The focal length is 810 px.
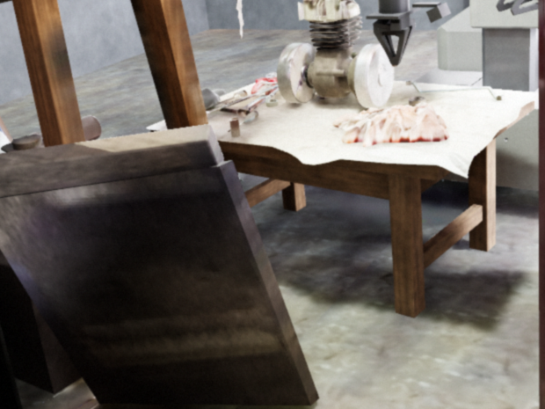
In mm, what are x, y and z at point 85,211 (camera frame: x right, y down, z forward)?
(-233, 9, 1001)

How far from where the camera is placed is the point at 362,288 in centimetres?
161.4

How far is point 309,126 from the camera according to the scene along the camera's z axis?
5.187 ft

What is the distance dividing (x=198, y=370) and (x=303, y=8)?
0.764 m

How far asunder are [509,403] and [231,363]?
16.78 inches

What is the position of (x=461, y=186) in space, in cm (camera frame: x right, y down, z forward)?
(47.5, -4.6, 204.8)

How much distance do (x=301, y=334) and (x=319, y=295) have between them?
0.144 metres

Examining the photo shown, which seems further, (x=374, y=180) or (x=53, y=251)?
(x=374, y=180)

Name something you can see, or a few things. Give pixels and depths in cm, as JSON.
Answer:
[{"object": "small metal engine", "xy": [337, 18], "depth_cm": 158.1}, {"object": "long silver wrench", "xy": [497, 98], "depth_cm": 159.7}]

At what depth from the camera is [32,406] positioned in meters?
1.352

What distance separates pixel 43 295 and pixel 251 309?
0.297m

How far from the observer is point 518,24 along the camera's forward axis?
179.6cm

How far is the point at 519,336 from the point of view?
1.401 m

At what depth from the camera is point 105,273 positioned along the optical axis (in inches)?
42.76

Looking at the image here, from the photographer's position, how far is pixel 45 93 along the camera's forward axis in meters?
1.198

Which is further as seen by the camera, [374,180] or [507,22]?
[507,22]

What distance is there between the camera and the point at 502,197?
1956 mm

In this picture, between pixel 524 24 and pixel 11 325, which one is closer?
pixel 11 325
